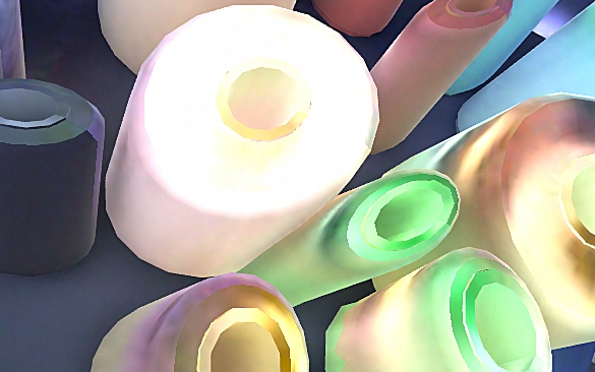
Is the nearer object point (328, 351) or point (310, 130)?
point (310, 130)

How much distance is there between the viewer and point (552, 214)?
0.22m

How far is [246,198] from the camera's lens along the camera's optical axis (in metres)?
0.20

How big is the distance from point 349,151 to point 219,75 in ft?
0.12

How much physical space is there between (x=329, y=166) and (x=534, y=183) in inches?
2.22

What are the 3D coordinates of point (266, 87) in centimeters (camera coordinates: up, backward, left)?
(2.6, -21.9, 0.8)

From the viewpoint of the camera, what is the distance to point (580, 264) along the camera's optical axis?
0.21m

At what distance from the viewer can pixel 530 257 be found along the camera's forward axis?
8.33 inches

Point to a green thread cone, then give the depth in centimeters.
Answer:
(412, 215), 22.2 centimeters

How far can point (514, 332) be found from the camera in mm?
212

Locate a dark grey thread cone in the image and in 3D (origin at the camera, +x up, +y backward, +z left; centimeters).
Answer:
(26, 169), at (0.4, -19.2, 6.5)

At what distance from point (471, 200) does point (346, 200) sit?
0.124ft

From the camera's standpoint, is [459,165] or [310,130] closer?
[310,130]

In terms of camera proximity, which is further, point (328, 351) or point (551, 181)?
point (328, 351)

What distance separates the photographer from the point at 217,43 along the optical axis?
0.21 metres

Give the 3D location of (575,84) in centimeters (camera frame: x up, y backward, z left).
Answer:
(3.3, -26.9, -8.9)

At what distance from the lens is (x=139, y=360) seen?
0.20 metres

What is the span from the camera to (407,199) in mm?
220

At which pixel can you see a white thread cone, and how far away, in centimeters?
(238, 95), 22.1 centimeters
